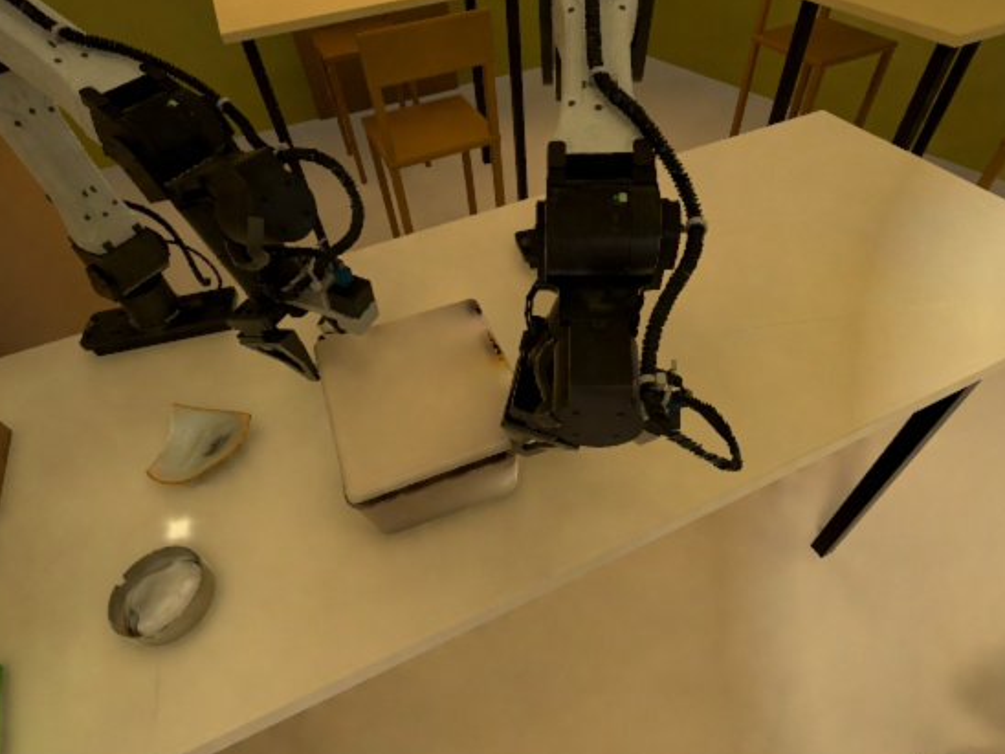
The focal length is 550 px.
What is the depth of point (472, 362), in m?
0.568
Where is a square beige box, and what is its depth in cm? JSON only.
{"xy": [398, 400], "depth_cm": 53.6}
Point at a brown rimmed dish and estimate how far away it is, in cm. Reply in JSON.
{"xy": [213, 439], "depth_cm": 64.3}
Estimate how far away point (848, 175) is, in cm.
96.0
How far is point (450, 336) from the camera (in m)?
0.591
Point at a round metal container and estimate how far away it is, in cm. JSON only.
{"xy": [184, 587], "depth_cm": 52.6}
